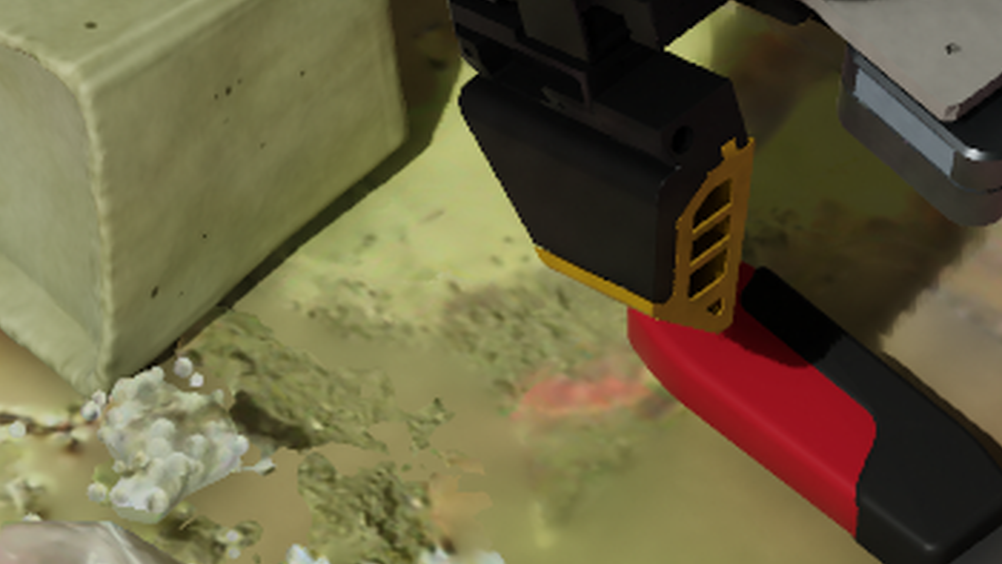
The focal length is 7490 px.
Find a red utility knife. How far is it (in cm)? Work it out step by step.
Pixel: (854, 430)
Edge pixels: (842, 529), (940, 406)
Apparent size = sqrt((940 - 842)**2 + (529 - 406)**2) = 157 px
Real size ~ 3.3 cm
Distance = focal length * real size / apparent size = 7490 * 3.3 / 157 = 157.4 cm
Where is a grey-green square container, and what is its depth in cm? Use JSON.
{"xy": [118, 84], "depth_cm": 153.4}
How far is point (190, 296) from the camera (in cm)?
159.0
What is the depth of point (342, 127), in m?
1.602
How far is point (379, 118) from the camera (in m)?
1.611
